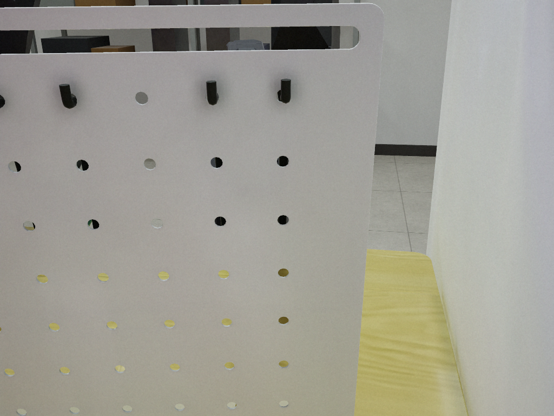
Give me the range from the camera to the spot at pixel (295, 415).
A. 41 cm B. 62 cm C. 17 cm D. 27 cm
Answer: D
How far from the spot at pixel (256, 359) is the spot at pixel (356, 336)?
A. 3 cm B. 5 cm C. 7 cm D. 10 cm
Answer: B
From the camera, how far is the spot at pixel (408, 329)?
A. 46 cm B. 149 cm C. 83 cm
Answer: A
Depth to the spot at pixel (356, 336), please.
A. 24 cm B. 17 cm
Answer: A
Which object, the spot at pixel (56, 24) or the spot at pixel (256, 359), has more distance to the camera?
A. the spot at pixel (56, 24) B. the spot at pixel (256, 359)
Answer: B
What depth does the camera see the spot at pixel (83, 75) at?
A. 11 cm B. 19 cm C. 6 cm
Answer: B
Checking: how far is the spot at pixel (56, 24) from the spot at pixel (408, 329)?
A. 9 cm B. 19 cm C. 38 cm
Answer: C
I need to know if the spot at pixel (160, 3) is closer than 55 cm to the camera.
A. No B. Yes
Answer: A
